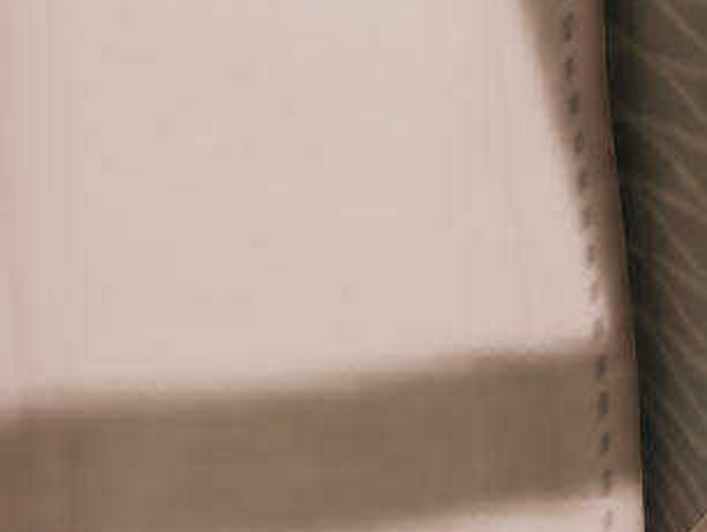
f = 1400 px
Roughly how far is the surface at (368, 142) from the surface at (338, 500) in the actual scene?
approximately 30 mm

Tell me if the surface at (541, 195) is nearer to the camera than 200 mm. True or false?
true

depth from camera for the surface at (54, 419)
approximately 117 mm

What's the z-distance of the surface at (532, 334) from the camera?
approximately 120 mm

